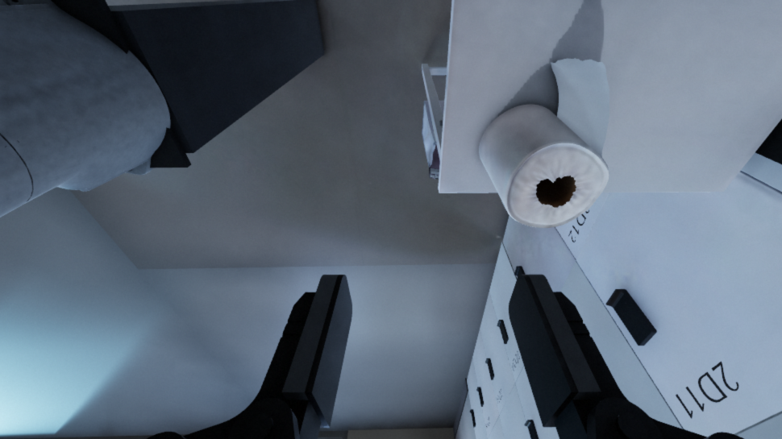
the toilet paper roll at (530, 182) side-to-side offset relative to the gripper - 103 mm right
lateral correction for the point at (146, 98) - left
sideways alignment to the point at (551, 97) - 148 mm right
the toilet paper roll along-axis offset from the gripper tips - 178 mm
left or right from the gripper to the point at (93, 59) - left
